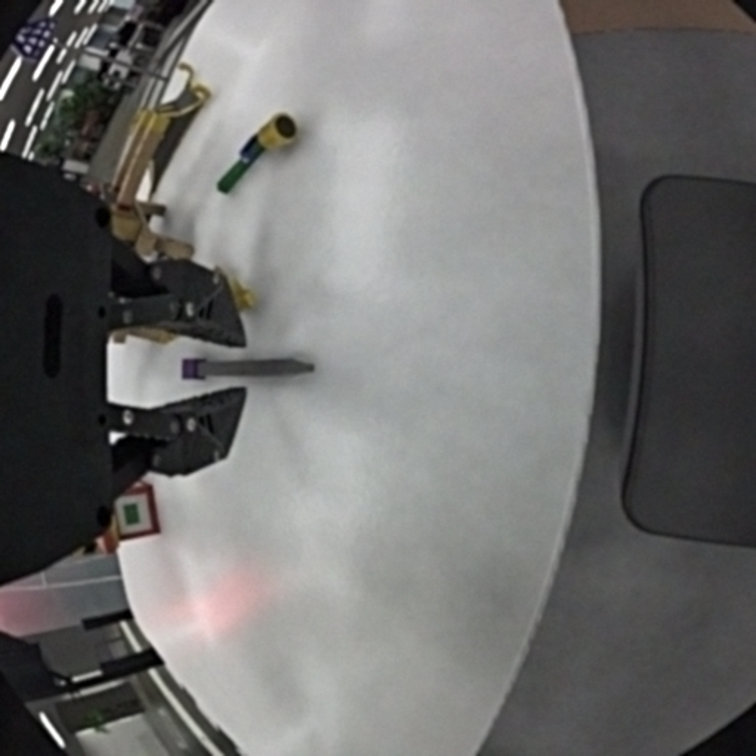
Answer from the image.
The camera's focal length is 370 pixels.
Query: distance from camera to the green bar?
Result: 234 mm
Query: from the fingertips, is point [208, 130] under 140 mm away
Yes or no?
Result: No
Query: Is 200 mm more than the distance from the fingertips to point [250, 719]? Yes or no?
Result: No
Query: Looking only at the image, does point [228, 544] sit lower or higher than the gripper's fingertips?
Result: Lower
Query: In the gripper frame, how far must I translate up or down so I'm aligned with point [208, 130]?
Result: Up 238 mm
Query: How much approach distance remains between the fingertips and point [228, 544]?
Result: 31 mm
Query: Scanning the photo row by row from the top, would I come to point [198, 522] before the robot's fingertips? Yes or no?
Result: No
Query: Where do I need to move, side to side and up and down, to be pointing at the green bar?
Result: Left 39 mm, then up 136 mm
